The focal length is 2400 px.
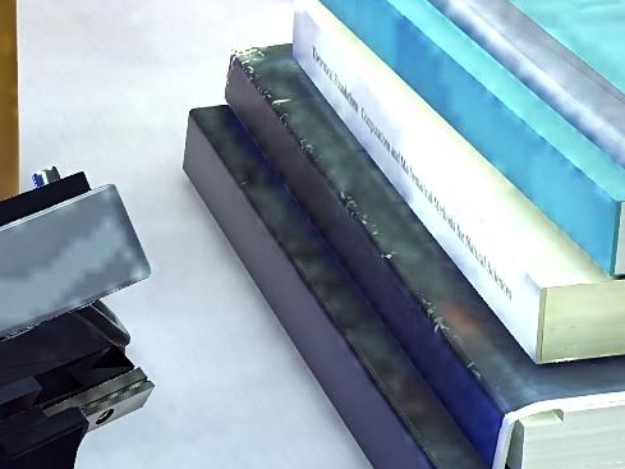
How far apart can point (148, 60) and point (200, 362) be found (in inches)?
10.81

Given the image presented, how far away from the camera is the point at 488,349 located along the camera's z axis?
663 millimetres

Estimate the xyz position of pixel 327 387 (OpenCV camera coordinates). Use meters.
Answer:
(0.005, 0.047, 0.732)

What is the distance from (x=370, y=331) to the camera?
72.0 cm

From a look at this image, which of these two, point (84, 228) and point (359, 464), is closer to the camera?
point (84, 228)

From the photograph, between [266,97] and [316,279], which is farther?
[266,97]

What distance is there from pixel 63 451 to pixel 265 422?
0.164 metres

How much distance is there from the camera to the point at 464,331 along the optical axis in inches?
26.52

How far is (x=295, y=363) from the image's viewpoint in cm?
75.8

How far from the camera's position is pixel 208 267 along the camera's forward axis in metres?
0.821

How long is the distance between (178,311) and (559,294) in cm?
18.2

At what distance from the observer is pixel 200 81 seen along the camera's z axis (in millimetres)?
984

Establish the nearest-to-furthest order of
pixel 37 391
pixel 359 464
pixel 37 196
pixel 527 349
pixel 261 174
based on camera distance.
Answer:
1. pixel 37 196
2. pixel 37 391
3. pixel 527 349
4. pixel 359 464
5. pixel 261 174

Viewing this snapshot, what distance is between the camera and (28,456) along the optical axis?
1.826 ft

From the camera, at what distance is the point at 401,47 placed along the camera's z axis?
2.535ft

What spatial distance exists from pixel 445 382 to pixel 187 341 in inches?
4.94

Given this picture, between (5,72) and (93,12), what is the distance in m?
0.245

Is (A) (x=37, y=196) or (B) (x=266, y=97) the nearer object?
(A) (x=37, y=196)

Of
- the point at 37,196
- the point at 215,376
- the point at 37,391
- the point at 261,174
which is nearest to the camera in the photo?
the point at 37,196

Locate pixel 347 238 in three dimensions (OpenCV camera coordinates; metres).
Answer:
(0.011, 0.001, 0.751)

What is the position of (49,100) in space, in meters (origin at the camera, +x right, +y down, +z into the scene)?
(-0.106, -0.054, 0.960)

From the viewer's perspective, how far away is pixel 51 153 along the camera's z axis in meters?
0.910

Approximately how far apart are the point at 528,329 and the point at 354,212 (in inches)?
4.31
